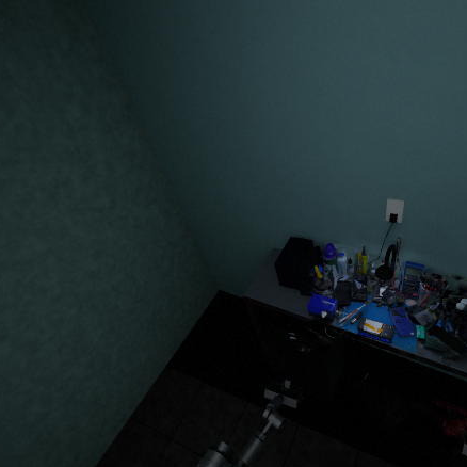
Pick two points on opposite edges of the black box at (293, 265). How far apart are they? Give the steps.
True size ~ 29.7 cm
Opposite edges: (283, 285), (307, 238)
Apparent size = sqrt((307 - 283)**2 + (285 - 238)**2) = 53 px
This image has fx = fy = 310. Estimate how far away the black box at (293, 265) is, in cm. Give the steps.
Distance from the camera = focal length * true size / apparent size = 310 * 29.7 / 53 = 173.7 cm
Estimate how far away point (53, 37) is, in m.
1.383
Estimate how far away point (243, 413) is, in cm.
208.4
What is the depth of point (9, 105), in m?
1.285
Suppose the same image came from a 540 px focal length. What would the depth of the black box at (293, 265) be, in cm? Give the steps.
Distance from the camera = focal length * true size / apparent size = 540 * 29.7 / 53 = 302.6 cm
